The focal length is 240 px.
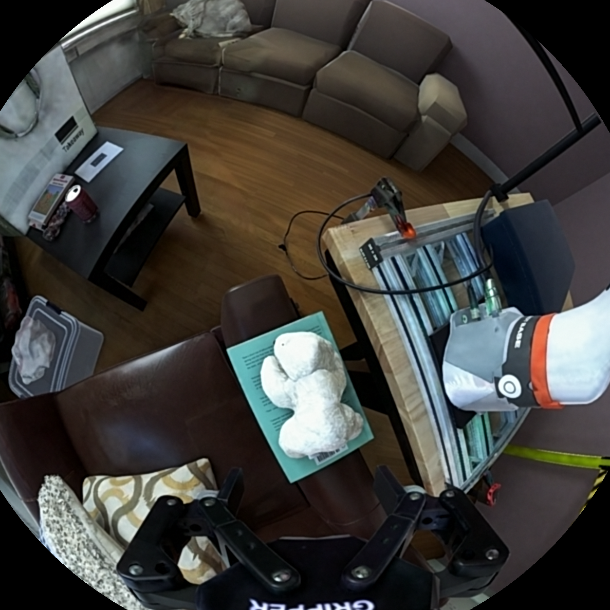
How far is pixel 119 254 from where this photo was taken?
2.452 feet

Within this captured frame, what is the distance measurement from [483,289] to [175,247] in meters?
1.161

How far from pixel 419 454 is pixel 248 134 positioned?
1723 mm

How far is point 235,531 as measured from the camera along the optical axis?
0.210 feet

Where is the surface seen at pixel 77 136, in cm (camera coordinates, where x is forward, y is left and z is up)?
(47.6, 87.7, 65.0)

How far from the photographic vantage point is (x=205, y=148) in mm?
1166

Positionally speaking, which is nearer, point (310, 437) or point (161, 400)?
point (310, 437)

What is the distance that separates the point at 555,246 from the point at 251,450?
3.258 ft

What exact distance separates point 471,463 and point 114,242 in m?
1.013

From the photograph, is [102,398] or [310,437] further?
[102,398]

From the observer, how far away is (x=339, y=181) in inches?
52.04

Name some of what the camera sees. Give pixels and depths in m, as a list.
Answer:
- white teddy bear (299, 379): 0.275 m
- red soda can (78, 193): 0.400 m
- yellow-green strip (513, 449): 0.947 m

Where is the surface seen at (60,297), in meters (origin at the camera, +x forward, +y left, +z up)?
(0.793, 1.246, 0.029)

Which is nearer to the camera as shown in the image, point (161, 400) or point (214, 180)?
point (161, 400)

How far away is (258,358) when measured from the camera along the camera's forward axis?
34.6cm

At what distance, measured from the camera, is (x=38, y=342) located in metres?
0.464

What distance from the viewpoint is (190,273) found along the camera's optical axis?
1.001 meters

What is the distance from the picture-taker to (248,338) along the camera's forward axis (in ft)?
1.231
